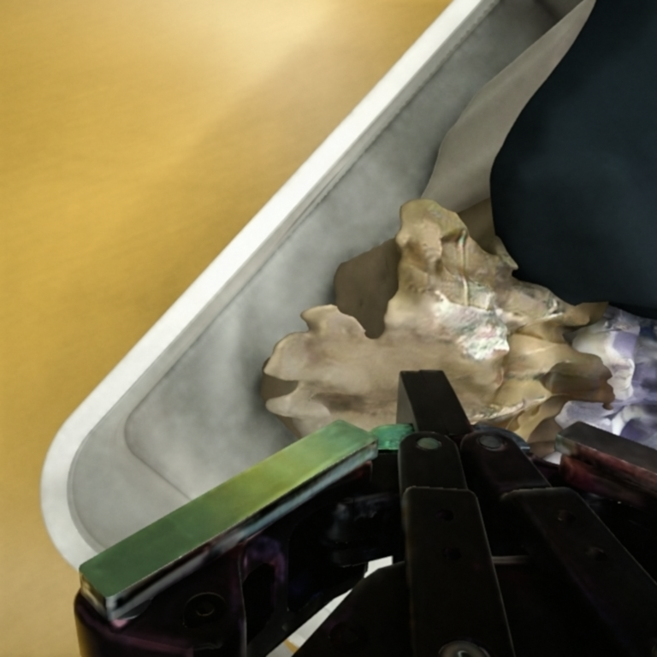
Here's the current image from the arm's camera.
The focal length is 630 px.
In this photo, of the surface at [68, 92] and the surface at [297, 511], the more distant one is the surface at [68, 92].
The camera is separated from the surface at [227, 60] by 33.8 centimetres.
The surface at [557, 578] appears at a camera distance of 9.0 centimetres.
